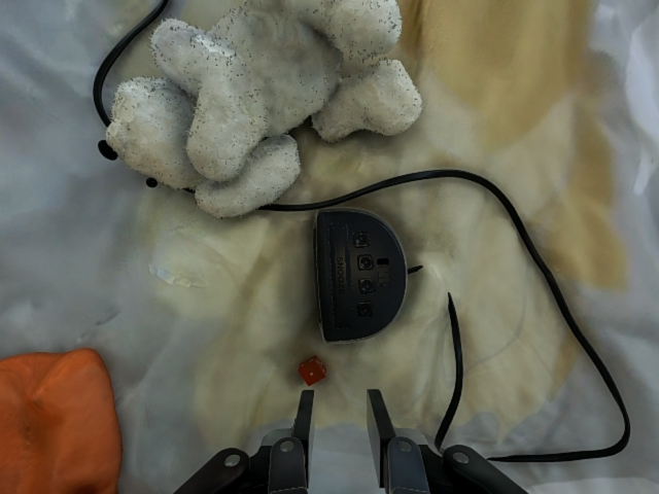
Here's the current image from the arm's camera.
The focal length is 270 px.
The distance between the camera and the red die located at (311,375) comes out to 207 millimeters.
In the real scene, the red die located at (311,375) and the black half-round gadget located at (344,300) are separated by 72 millimeters, point to point.
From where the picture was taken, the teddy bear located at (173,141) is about 156 millimeters away.
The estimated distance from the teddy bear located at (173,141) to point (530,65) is 247 millimeters.
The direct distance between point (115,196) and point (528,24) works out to 327 millimeters.
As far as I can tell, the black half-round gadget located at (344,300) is 180 millimeters from the camera.
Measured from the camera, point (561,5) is 195 millimeters away.
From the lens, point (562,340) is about 218 millimeters away.
